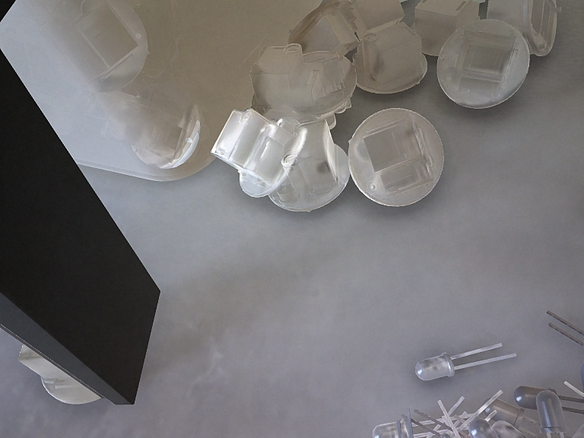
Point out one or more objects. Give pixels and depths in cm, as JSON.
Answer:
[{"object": "loose led", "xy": [433, 367], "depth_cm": 12.1}, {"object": "piled translucent plastic cap", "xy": [376, 62], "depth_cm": 18.4}]

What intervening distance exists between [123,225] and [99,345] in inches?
3.75

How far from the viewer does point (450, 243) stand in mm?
148

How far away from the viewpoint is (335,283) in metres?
0.147

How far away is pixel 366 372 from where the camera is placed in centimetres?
12.9

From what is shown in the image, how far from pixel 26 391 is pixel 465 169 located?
0.149 metres

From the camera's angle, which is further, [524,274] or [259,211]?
[259,211]

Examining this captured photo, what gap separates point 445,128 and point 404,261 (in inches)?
2.27

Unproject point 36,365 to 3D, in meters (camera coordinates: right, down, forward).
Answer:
(-0.066, 0.038, 0.131)

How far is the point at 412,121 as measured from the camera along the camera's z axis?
0.500 ft

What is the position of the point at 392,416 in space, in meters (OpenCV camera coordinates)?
(0.024, 0.048, 0.121)

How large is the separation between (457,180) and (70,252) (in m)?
0.122

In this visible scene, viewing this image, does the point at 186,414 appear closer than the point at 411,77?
Yes

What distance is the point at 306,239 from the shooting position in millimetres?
159

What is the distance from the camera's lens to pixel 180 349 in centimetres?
14.3

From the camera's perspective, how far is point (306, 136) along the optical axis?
158 mm

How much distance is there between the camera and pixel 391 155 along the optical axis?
167 millimetres

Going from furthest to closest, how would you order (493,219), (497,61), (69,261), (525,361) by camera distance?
(497,61)
(493,219)
(525,361)
(69,261)
